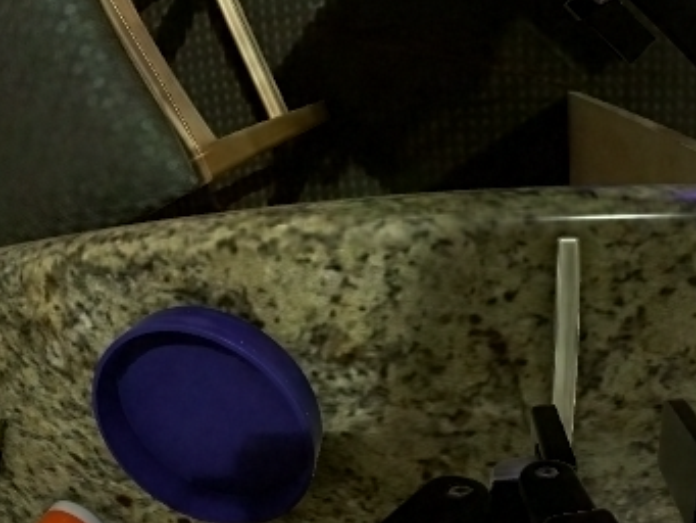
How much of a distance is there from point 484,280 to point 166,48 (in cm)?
118.5

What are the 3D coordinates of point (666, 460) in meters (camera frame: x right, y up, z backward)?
(0.085, -0.053, -0.136)

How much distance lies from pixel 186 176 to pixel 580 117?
2.178 feet

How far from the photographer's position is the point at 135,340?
0.277 meters

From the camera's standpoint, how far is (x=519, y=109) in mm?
1109

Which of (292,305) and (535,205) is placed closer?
(535,205)

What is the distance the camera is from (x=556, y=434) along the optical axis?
0.129m

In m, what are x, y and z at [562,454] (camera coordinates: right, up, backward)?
(0.047, -0.042, -0.118)

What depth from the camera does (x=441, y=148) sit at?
1.170m

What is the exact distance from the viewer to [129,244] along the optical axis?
10.50 inches

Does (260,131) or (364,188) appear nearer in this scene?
(260,131)

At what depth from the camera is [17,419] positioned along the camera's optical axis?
1.061 feet

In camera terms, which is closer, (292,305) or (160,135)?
(292,305)

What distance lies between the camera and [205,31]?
1.185 meters

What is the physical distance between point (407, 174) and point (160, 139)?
2.174 ft

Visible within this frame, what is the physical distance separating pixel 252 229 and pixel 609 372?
6.58 inches

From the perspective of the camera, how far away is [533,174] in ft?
3.762
